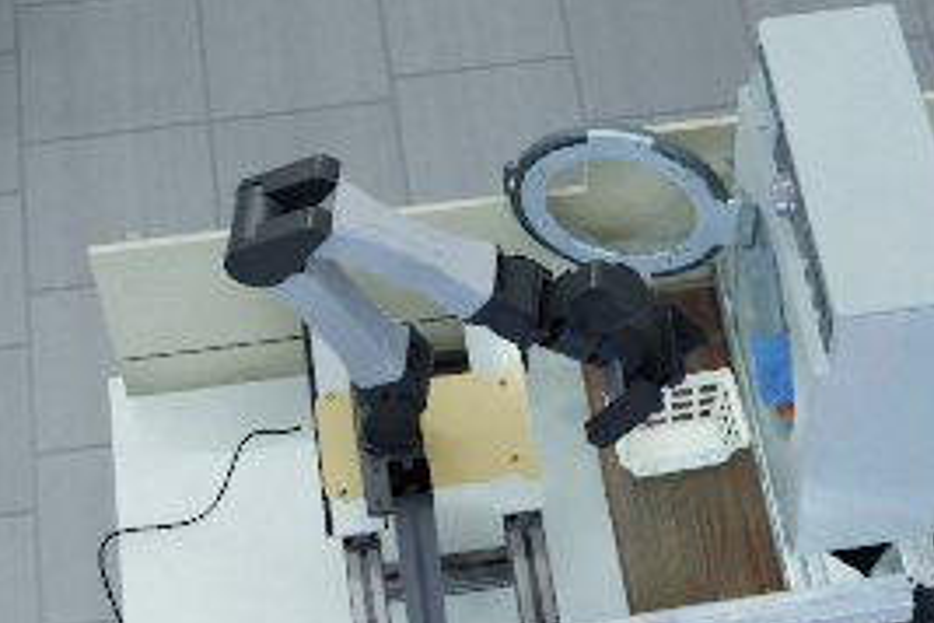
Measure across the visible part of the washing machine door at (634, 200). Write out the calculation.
Real size ≈ 25.8 cm
Edge pixels: (503, 175), (738, 221)
Apparent size = sqrt((738 - 503)^2 + (221 - 175)^2) = 239 px
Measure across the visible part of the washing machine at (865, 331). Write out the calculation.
Real size ≈ 57.4 cm
Edge pixels: (792, 14), (913, 538)
Apparent size = sqrt((913 - 792)^2 + (538 - 14)^2) = 538 px
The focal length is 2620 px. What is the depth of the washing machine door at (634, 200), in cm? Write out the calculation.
Distance = focal length * real size / apparent size = 2620 * 25.8 / 239 = 282.8 cm
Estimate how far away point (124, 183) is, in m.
4.24
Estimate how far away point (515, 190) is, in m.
2.86
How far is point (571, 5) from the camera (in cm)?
448.3
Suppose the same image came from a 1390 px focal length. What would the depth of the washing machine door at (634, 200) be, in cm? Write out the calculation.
Distance = focal length * real size / apparent size = 1390 * 25.8 / 239 = 150.1 cm
